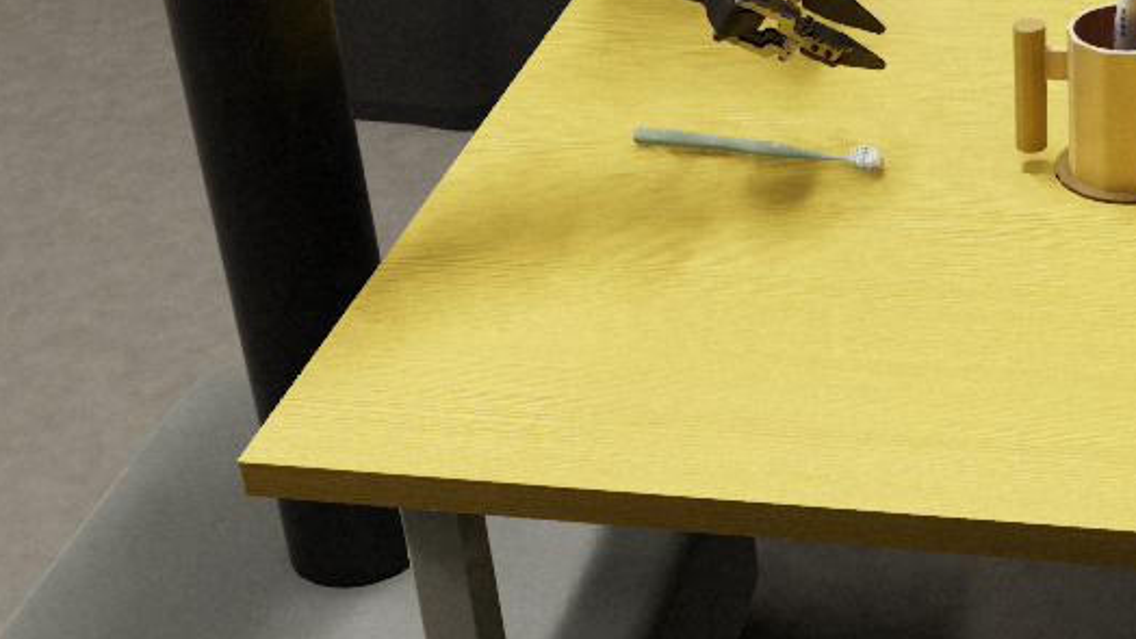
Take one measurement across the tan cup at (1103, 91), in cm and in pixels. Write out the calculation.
Physical span ~ 12.6 cm
Edges: (1103, 4), (1103, 190)
Span in the image = 190 - 4 = 186 px
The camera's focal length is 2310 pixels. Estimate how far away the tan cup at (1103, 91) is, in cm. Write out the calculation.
Depth = focal length * physical span / span in the image = 2310 * 12.6 / 186 = 156.5 cm
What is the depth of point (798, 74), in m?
1.742
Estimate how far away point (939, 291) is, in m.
1.452
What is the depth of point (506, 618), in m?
1.970
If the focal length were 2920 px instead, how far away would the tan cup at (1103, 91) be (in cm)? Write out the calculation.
Depth = focal length * physical span / span in the image = 2920 * 12.6 / 186 = 197.8 cm
